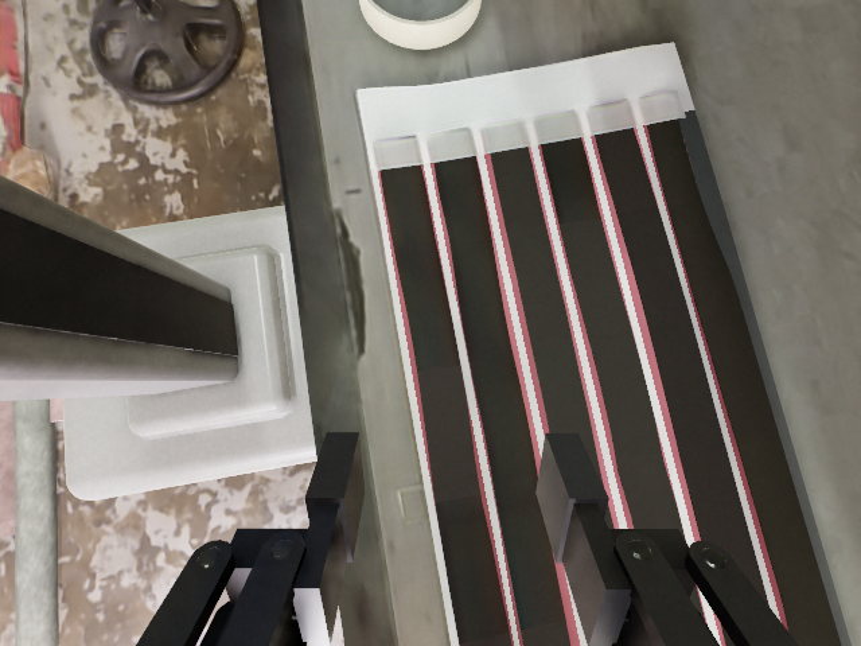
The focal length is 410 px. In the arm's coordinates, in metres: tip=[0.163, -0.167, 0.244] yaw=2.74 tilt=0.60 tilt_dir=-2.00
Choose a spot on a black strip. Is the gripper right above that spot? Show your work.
Black strip: at (472, 596)
Spot straight below the gripper: (434, 414)
Error right in the picture ≈ 0.020 m
Error up in the picture ≈ -0.096 m
Picture right, in the arm's axes = (cos(yaw), sin(yaw)) = (cos(2.74), sin(2.74)) = (-0.920, 0.391)
Picture up, in the arm's axes = (-sin(yaw), cos(yaw)) = (-0.391, -0.920)
Move = error right * picture right + error up * picture up = 0.020 * (-0.920, 0.391) + (-0.096) * (-0.391, -0.920) = (0.019, 0.096) m
Target = tip + move = (0.163, -0.167) + (0.019, 0.096) = (0.182, -0.071) m
Distance to move = sqrt(0.019^2 + 0.096^2) = 0.098 m
Lined up (within 0.02 m)? 0.098 >= 0.02, so no
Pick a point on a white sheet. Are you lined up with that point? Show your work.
White sheet: at (665, 93)
Spot straight below the gripper: (434, 414)
Error right in the picture ≈ 0.151 m
Error up in the picture ≈ 0.205 m
Picture right, in the arm's axes = (cos(yaw), sin(yaw)) = (cos(2.74), sin(2.74)) = (-0.920, 0.391)
Picture up, in the arm's axes = (-sin(yaw), cos(yaw)) = (-0.391, -0.920)
Move = error right * picture right + error up * picture up = 0.151 * (-0.920, 0.391) + 0.205 * (-0.391, -0.920) = (-0.219, -0.130) m
Target = tip + move = (0.163, -0.167) + (-0.219, -0.130) = (-0.056, -0.297) m
Distance to move = sqrt((-0.219)^2 + (-0.130)^2) = 0.255 m
Lined up (within 0.02 m)? 0.255 >= 0.02, so no
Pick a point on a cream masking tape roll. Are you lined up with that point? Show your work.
Cream masking tape roll: at (447, 35)
Spot straight below the gripper: (434, 414)
Error right in the picture ≈ 0.008 m
Error up in the picture ≈ 0.244 m
Picture right, in the arm's axes = (cos(yaw), sin(yaw)) = (cos(2.74), sin(2.74)) = (-0.920, 0.391)
Picture up, in the arm's axes = (-sin(yaw), cos(yaw)) = (-0.391, -0.920)
Move = error right * picture right + error up * picture up = 0.008 * (-0.920, 0.391) + 0.244 * (-0.391, -0.920) = (-0.103, -0.221) m
Target = tip + move = (0.163, -0.167) + (-0.103, -0.221) = (0.060, -0.388) m
Distance to move = sqrt((-0.103)^2 + (-0.221)^2) = 0.244 m
Lined up (within 0.02 m)? 0.244 >= 0.02, so no
